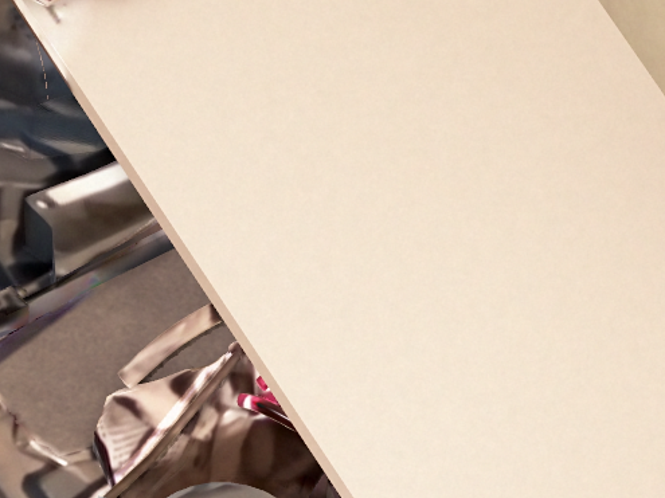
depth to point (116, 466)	2.43 m
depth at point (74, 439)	2.46 m
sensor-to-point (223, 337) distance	2.52 m
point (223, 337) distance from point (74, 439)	0.13 m
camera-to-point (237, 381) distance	2.44 m
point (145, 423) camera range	2.44 m
